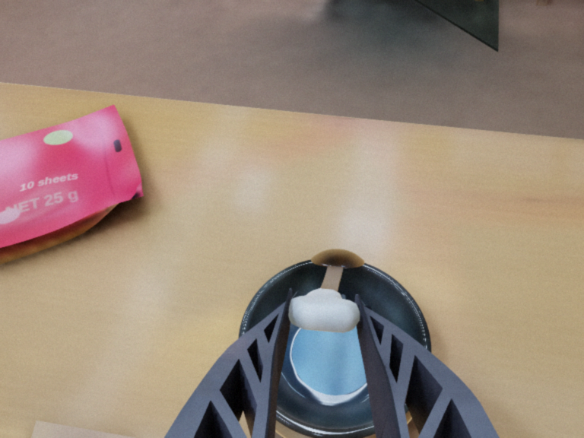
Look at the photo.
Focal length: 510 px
Do you think the long spoon at (x=313, y=310) or point (x=297, y=415) is closer to the camera?

long spoon at (x=313, y=310)

How far is point (x=290, y=281) from where the picture was taken (inches)? Leave out the unit.

10.8

Does the gap between the lens and point (x=20, y=252) exceed 20 inches? Reply YES or NO.

NO

